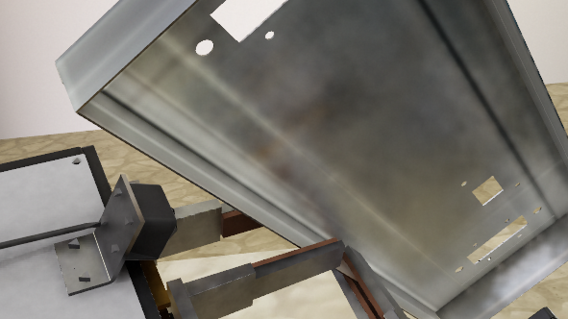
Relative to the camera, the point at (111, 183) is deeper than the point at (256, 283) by 1.793 metres.
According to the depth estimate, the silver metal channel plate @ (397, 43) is 0.297 metres from the camera.
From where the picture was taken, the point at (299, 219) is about 0.358 metres away.
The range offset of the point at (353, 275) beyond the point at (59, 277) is 0.091 metres.
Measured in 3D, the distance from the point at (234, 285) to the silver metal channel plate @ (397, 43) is 0.127 metres.
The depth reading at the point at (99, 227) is 0.293 metres.
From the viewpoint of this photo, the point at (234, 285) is 0.302 metres away.
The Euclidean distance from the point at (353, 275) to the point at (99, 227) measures 0.144 metres.
